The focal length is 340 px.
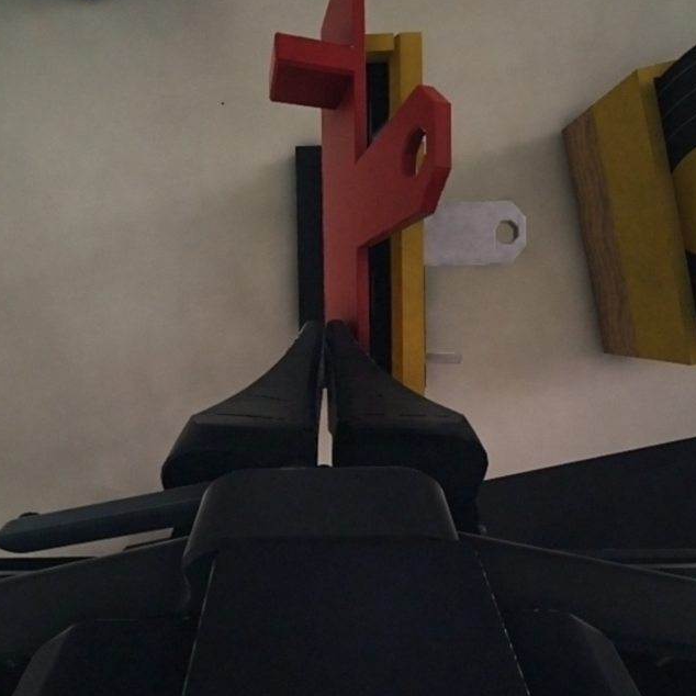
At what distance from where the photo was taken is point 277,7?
9.16 inches

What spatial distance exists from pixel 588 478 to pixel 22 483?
1.469ft

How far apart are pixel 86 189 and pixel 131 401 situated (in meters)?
0.17

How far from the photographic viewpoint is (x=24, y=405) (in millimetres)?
254

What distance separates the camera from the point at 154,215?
0.799 ft

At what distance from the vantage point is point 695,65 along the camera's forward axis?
0.17 meters

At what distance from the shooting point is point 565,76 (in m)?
0.25

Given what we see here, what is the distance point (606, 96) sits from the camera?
211 millimetres

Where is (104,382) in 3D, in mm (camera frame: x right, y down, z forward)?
(-194, 26, 255)

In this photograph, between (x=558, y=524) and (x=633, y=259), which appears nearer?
(x=633, y=259)

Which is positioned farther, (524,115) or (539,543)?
(539,543)

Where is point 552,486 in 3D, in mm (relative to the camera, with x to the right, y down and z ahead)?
(155, 105, 282)

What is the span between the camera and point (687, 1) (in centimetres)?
24.8

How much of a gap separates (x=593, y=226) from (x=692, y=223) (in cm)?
5.7

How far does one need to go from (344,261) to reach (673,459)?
319 mm

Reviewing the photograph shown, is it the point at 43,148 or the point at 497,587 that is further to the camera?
the point at 43,148

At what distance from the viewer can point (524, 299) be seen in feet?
0.87

